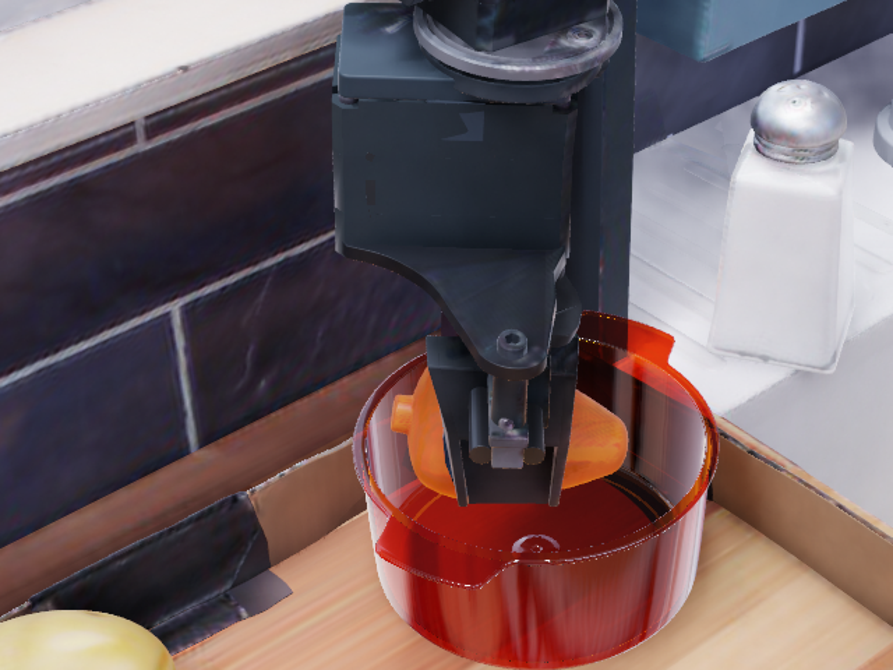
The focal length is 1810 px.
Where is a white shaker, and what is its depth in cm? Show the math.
Position in the image: (790, 143)
Opposite edges: (774, 365), (815, 82)
Size in pixels = √((815 - 774)² + (365 - 82)²) = 286 px
Physical size ≈ 8.1 cm
Distance = focal length · physical size / size in pixels = 1810 · 8.1 / 286 = 51.3 cm
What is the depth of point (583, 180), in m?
0.48
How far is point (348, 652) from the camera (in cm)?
42.4
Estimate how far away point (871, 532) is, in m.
0.42
